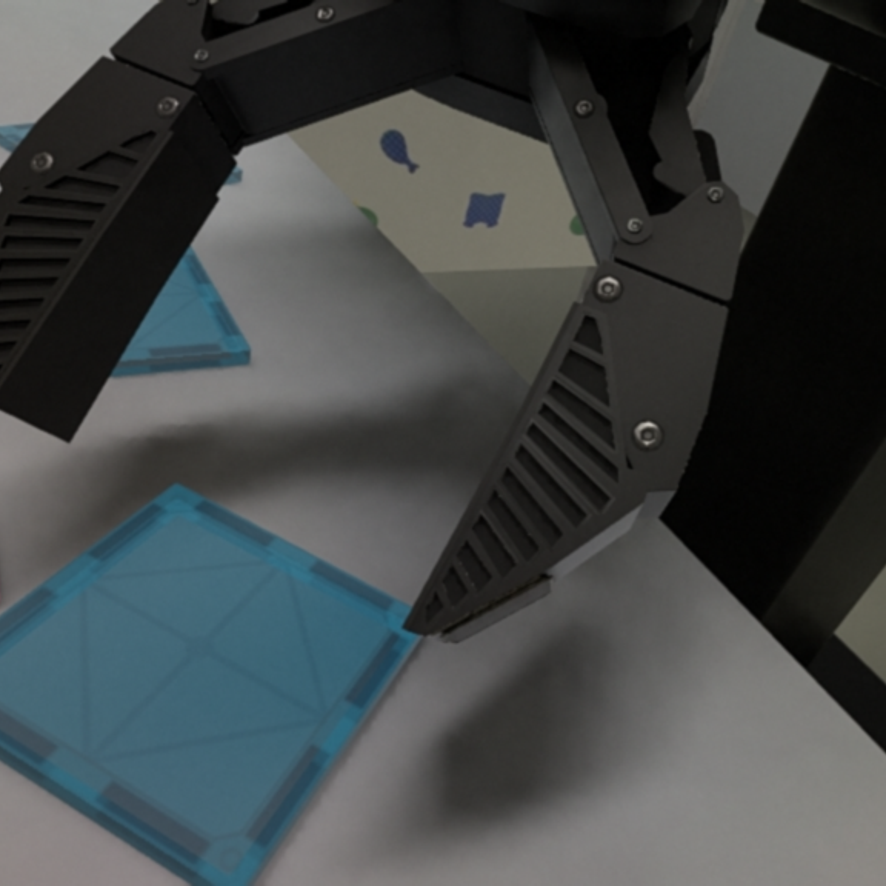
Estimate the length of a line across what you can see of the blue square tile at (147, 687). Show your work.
True size ~ 7.6 cm
Endpoints: (70, 806), (255, 523)
Apparent size = sqrt((255 - 70)**2 + (806 - 523)**2) = 338 px
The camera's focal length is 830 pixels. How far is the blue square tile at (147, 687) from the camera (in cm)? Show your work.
Distance = focal length * true size / apparent size = 830 * 7.6 / 338 = 18.7 cm
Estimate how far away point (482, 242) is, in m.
1.053
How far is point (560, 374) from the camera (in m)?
0.144
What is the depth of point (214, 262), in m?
0.320
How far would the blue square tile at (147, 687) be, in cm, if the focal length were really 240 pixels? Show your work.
Distance = focal length * true size / apparent size = 240 * 7.6 / 338 = 5.4 cm
